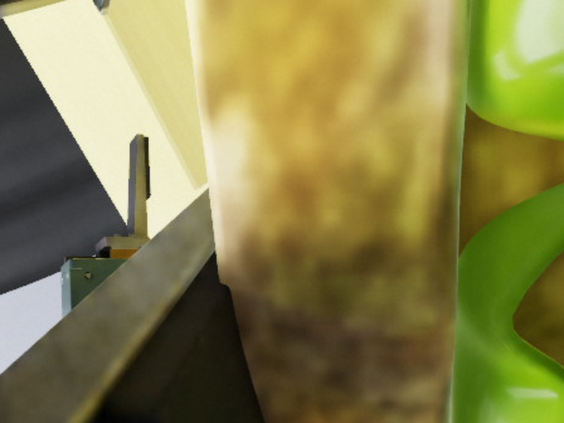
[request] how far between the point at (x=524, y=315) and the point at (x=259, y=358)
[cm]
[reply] Roughly 2.4 cm.
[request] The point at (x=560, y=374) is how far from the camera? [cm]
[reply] About 5.1 cm from the camera.
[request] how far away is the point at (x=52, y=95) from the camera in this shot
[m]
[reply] Maybe 0.886 m.
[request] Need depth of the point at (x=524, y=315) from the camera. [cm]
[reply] The point at (x=524, y=315) sits about 5.5 cm away.
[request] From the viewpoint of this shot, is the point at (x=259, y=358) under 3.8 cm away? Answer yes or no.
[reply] no
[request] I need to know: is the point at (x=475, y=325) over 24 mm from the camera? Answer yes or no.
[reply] yes
